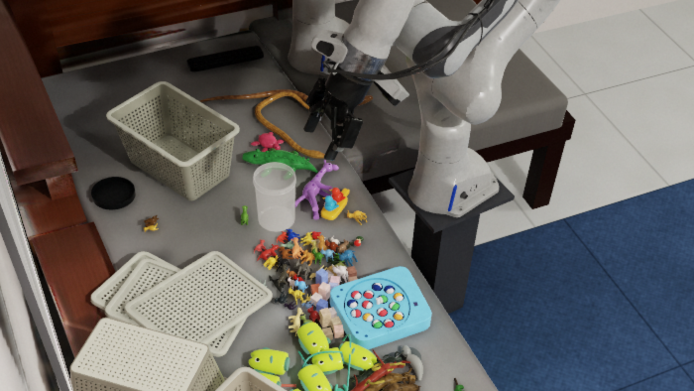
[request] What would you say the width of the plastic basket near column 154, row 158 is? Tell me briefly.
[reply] About 0.9 feet across.
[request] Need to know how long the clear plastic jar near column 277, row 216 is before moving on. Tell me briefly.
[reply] I make the clear plastic jar near column 277, row 216 about 0.5 feet.
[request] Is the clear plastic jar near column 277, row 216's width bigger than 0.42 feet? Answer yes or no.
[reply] no
